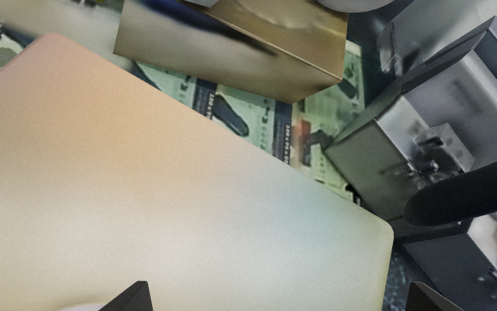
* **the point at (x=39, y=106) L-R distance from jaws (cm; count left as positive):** +13
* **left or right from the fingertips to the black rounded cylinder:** right
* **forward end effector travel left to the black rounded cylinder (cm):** 19
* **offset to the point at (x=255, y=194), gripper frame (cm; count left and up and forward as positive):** (+1, -5, +14)
